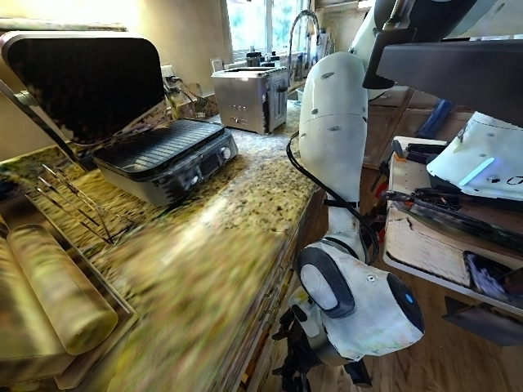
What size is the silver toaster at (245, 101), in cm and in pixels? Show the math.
Physical size: about 27.7 cm
Opposite edges: (216, 101), (287, 101)
Size in pixels = 287 - 216 = 71 px
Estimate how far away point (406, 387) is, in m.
0.72
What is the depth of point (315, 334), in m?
0.27
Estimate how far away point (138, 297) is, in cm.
23.3
